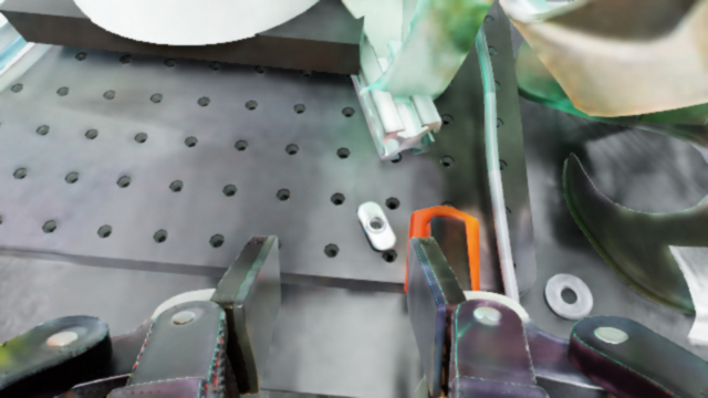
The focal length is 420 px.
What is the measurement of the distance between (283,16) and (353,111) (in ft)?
0.185

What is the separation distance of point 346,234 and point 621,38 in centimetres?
12.8

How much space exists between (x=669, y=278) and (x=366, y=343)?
13.5 centimetres

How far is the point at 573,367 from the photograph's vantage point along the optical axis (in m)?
0.069

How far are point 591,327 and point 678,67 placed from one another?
54 mm

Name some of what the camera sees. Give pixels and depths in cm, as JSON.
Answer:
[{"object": "rail nut", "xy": [382, 244], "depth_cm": 18.2}, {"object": "washer", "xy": [555, 287], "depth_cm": 18.5}]

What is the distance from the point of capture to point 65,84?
0.227 m

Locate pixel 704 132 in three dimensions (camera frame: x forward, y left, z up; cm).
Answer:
(21.9, -18.2, 3.5)

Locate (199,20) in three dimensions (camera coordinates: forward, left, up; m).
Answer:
(0.180, 0.066, 0.076)

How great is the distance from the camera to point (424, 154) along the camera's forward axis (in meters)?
0.207

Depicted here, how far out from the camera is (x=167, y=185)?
19.9cm

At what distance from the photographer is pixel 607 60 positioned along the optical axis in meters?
0.089

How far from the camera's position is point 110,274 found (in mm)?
192

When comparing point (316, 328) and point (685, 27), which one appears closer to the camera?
point (685, 27)

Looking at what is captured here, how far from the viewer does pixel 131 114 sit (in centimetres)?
21.8

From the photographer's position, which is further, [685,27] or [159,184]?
[159,184]

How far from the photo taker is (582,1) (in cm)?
8.2

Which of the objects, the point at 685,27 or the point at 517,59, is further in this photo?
the point at 517,59
